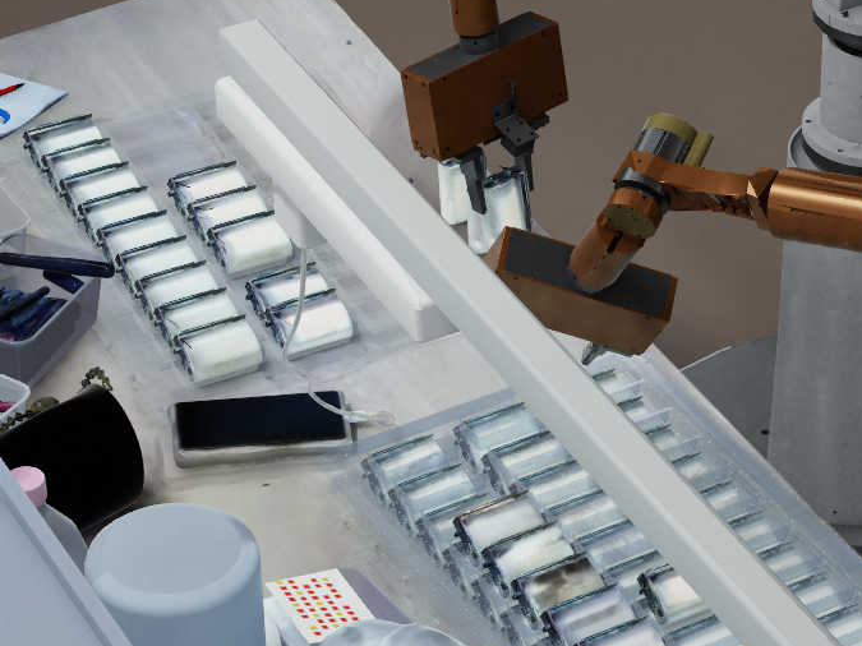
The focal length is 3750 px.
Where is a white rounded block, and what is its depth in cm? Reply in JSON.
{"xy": [227, 235], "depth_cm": 362.3}
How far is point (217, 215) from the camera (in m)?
3.65
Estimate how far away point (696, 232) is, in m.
5.00
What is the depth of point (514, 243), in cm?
316.0
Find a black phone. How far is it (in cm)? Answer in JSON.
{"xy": [233, 427], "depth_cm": 340.1}
